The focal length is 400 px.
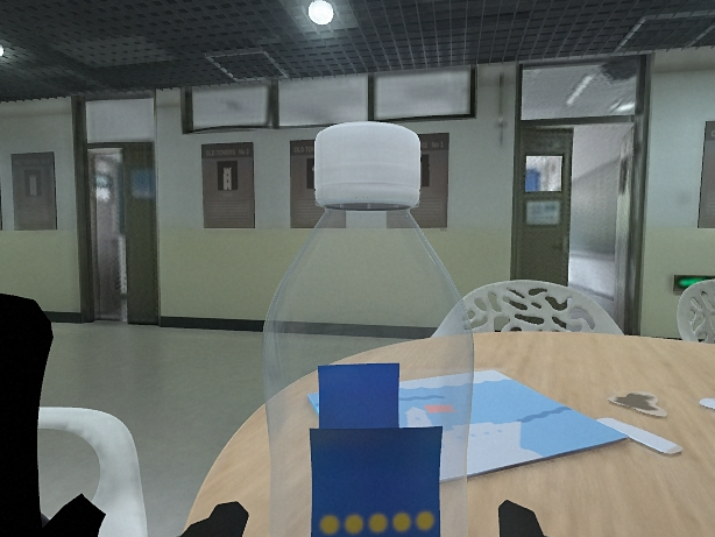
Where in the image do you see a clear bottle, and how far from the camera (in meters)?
(376, 473), 0.103 meters

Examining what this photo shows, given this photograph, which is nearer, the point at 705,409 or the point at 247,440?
the point at 247,440

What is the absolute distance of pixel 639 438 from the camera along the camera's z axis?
14.39 inches

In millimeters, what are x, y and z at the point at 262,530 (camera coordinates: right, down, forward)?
(-61, 171, 266)

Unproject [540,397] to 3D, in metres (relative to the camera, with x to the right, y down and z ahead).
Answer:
(0.219, 0.152, 0.460)

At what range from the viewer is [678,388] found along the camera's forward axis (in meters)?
0.495

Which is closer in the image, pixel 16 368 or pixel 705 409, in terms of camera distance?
pixel 16 368

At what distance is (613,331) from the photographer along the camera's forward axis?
3.779 ft

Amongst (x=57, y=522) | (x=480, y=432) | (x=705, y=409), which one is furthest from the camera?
(x=705, y=409)

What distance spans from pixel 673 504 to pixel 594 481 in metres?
0.051

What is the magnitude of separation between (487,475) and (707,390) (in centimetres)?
38.3

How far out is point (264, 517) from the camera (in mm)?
278

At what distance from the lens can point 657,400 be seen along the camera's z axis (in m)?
0.454

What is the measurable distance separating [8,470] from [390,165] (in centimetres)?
10.5

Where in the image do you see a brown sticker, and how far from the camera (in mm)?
[642,403], 445 mm

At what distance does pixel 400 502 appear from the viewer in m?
0.104

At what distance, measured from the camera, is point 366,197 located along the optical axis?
0.362ft

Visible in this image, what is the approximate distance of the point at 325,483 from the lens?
0.103 m

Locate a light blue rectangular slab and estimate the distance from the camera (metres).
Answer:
(515, 414), 0.419 metres

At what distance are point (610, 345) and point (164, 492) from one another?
1694mm
